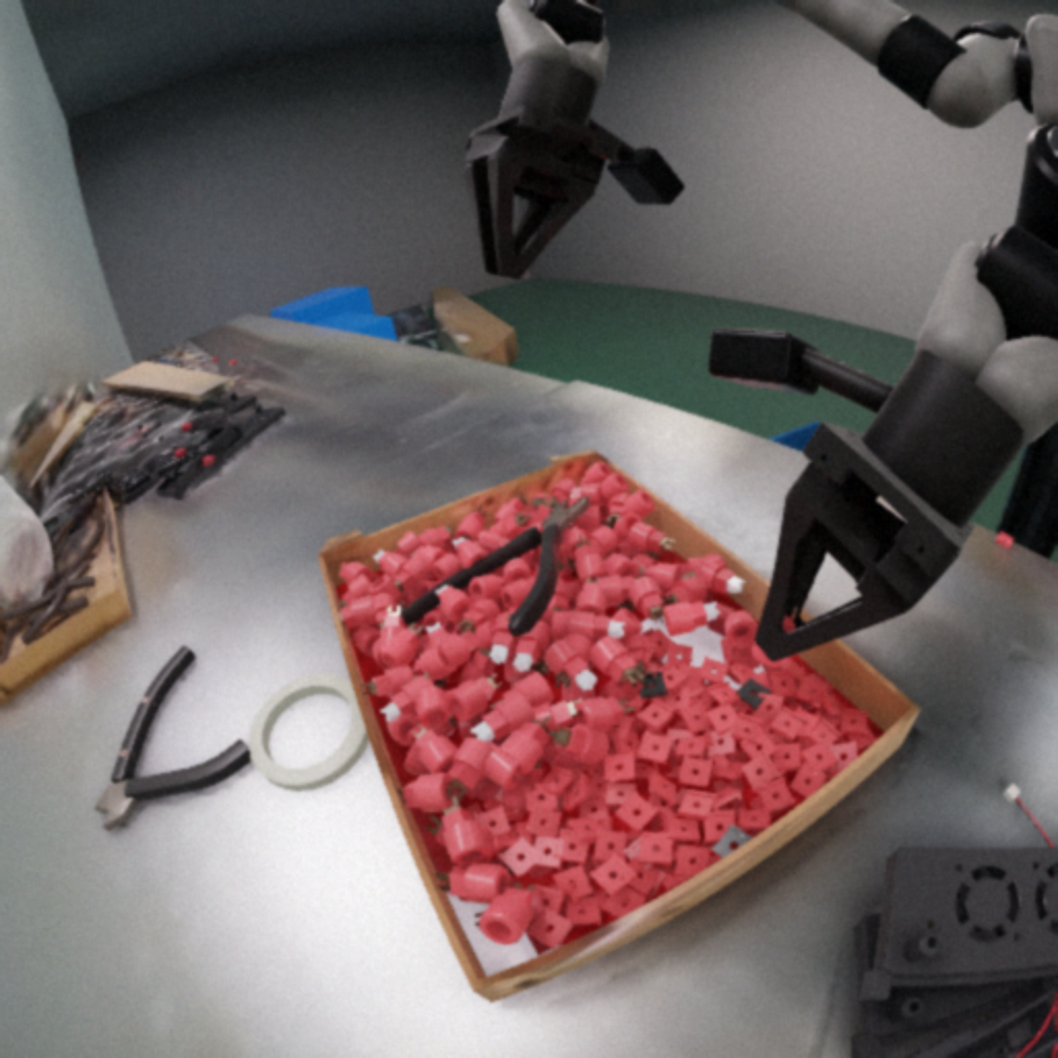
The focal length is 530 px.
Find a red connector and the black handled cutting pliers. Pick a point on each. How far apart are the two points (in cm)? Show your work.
Red connector: pixel (525, 643), depth ≈ 28.0 cm
Black handled cutting pliers: pixel (550, 534), depth ≈ 32.3 cm
Gap in the image plane ≈ 6.0 cm
Depth gap = 32.3 − 28.0 = 4.3 cm
Straight-line distance = √(gap in the image plane² + depth gap²) = √(6.0² + 4.3²) = 7.4 cm
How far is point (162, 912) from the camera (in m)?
0.182
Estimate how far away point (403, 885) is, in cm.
20.2
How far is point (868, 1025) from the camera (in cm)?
10.5
